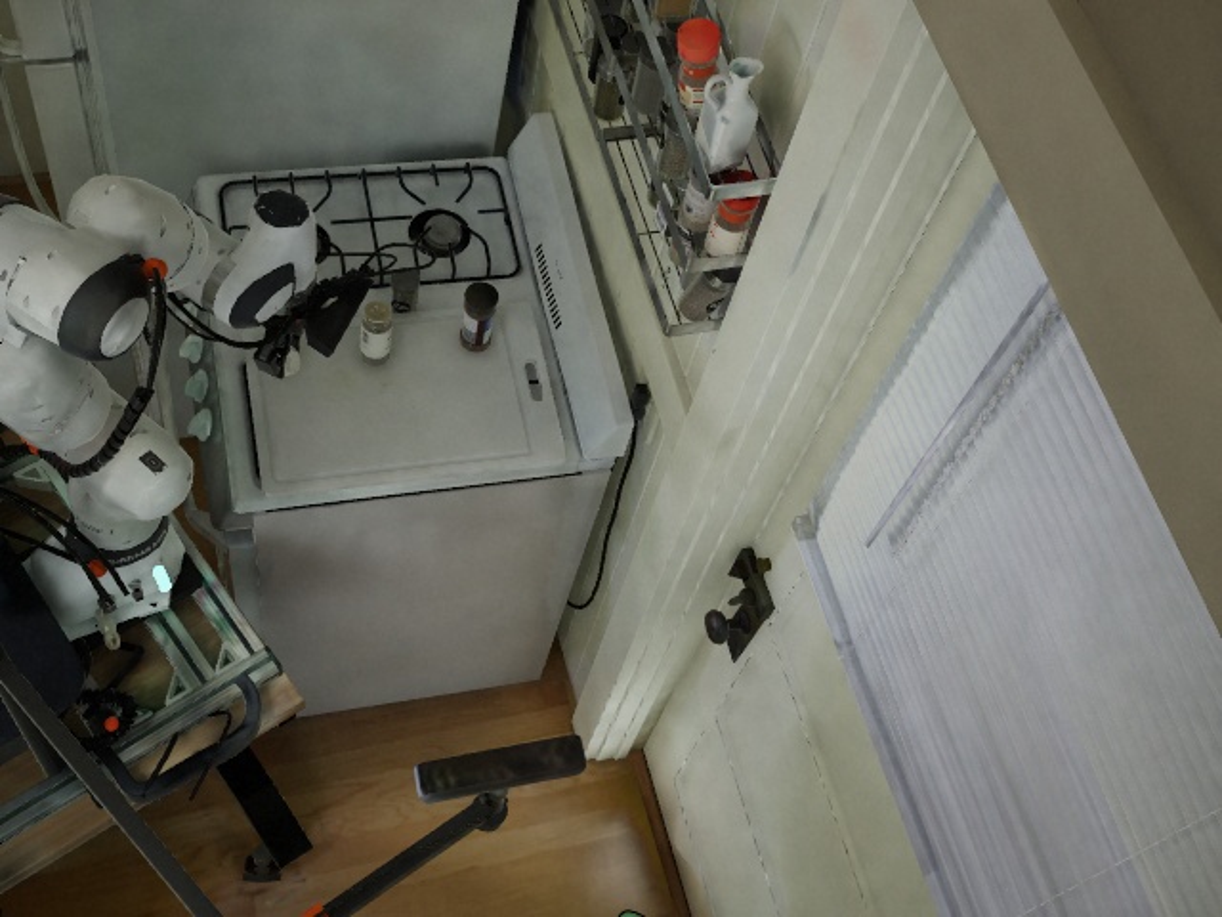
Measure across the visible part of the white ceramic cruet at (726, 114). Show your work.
Real span ≈ 5.9 cm
Edge pixels: (700, 109), (756, 121)
Span in the image = √((756 - 700)² + (121 - 109)²) = 57 px
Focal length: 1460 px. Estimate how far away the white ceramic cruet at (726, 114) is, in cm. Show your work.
Depth = focal length × real span / span in the image = 1460 × 5.9 / 57 = 151.1 cm
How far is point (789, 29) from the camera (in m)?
1.49
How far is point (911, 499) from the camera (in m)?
1.60
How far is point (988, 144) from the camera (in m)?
1.12
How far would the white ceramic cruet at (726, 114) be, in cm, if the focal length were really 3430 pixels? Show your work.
Depth = focal length × real span / span in the image = 3430 × 5.9 / 57 = 355.0 cm
